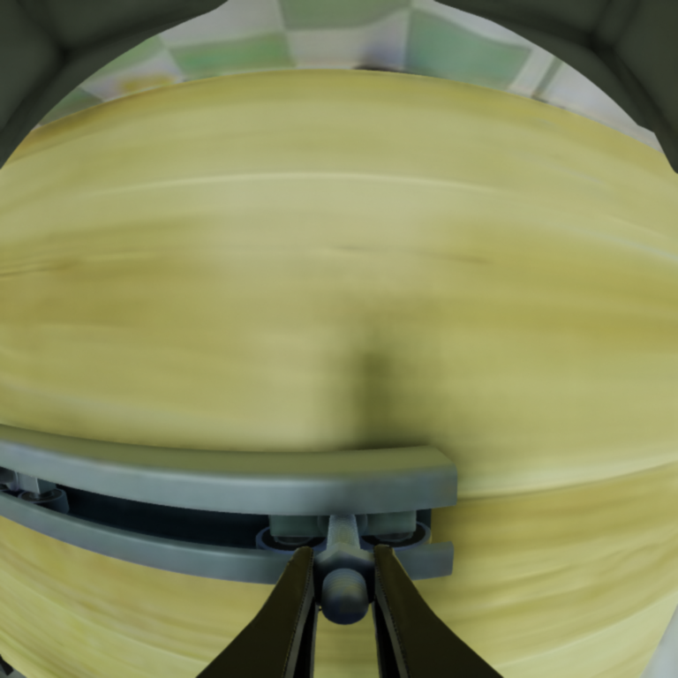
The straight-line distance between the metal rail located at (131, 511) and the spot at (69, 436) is 61 millimeters.
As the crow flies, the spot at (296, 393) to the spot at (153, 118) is 222 millimeters.
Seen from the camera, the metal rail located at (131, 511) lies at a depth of 159 millimeters.
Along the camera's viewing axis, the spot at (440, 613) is 153 millimeters out.
